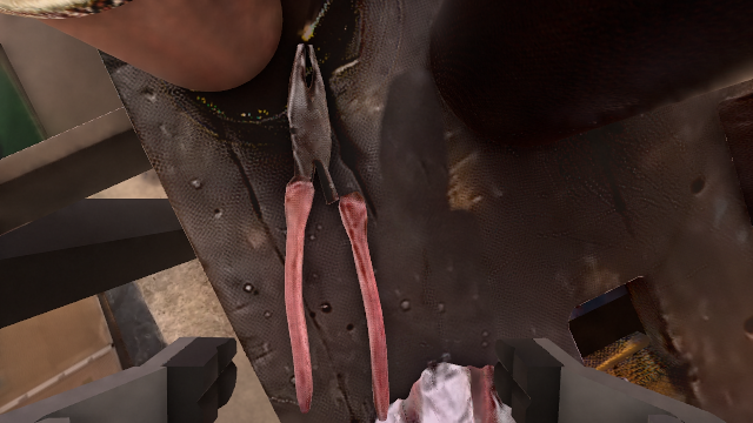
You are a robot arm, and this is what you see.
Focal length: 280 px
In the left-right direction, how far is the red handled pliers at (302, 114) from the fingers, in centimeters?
Left 3.9 cm.

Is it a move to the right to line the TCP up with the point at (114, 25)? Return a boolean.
False

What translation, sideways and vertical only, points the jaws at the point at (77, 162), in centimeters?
Left 24.0 cm, up 7.8 cm.

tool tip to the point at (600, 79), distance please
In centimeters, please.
12.5 cm.

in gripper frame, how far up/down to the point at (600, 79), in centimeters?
Up 9.2 cm.

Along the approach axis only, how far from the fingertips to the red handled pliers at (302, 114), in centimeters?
9.4 cm.

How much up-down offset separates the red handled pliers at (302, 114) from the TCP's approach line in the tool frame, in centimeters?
Up 10.1 cm.

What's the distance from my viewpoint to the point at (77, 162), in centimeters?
23.4 cm.

